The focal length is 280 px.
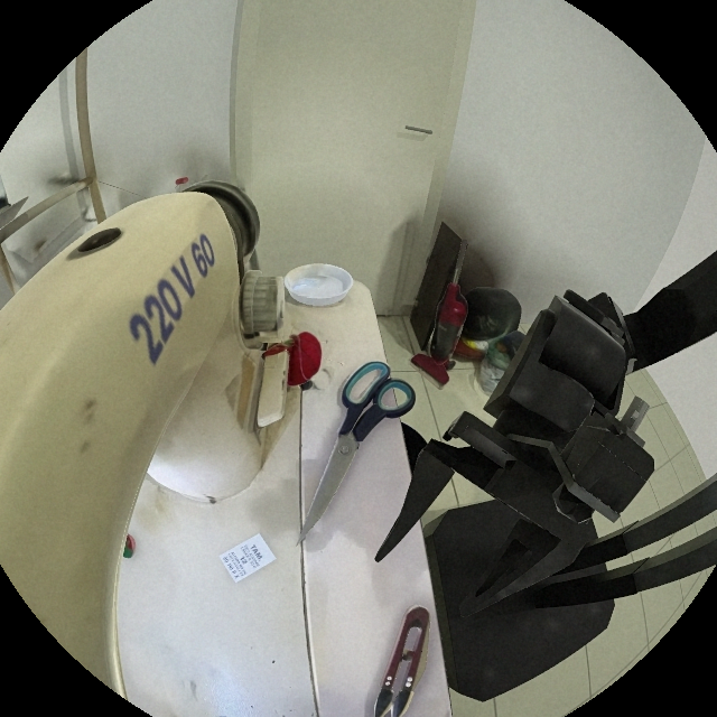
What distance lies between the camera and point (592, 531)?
59.9cm

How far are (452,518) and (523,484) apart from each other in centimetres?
68.5

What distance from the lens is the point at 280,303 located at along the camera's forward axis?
0.677 ft

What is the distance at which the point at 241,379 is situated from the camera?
0.198 metres

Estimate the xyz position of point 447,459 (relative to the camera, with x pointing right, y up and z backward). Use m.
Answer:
(0.050, -0.057, -0.148)

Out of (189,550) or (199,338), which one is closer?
(199,338)

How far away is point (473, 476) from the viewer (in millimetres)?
164

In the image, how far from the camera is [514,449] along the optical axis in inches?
4.87

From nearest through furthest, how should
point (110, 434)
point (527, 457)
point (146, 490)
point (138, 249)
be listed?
point (110, 434) < point (138, 249) < point (527, 457) < point (146, 490)

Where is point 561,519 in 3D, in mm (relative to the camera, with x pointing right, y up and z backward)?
(107, -85, -106)

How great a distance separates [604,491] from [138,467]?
0.497ft

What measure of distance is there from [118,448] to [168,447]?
3.20 inches

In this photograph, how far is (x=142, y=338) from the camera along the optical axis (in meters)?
0.083

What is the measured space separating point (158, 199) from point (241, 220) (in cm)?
8.4

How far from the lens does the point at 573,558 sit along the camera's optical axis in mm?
94

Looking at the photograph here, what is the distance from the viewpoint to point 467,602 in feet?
0.410

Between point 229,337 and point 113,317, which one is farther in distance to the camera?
point 229,337
